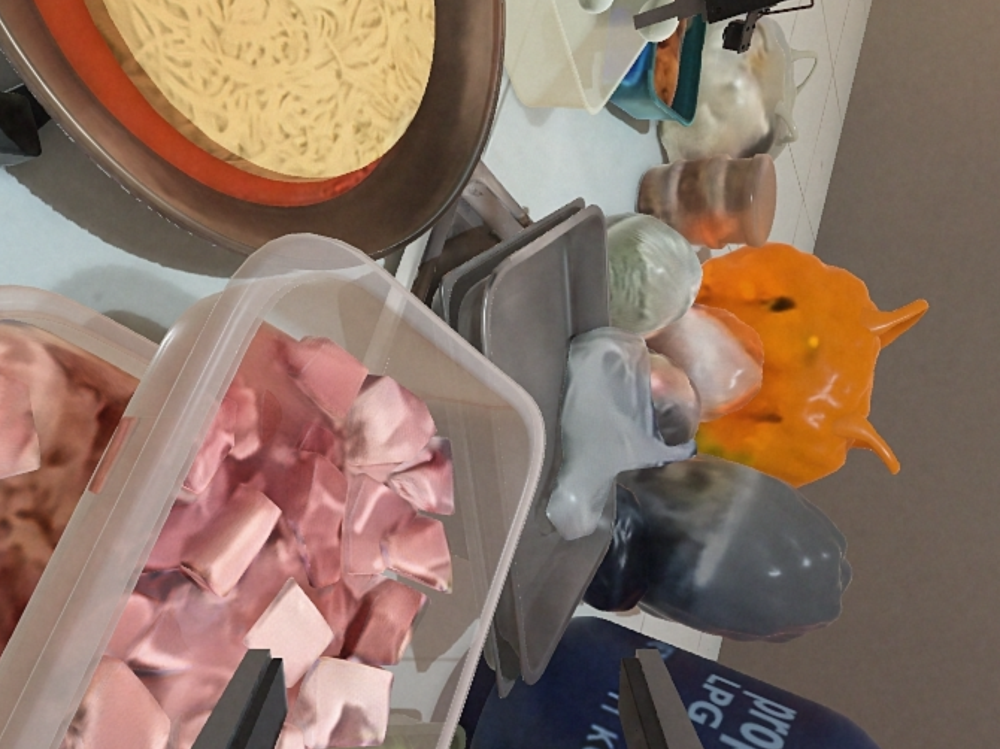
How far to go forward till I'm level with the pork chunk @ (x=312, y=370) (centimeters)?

23.7 cm

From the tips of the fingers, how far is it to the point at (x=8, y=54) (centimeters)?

30.5 cm

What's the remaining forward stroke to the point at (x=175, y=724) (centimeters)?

14.1 cm

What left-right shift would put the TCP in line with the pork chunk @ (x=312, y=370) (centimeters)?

left by 8.6 cm

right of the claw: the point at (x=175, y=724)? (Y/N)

N

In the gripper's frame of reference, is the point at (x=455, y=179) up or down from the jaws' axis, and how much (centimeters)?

up by 9.0 cm

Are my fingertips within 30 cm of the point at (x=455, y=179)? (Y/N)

N

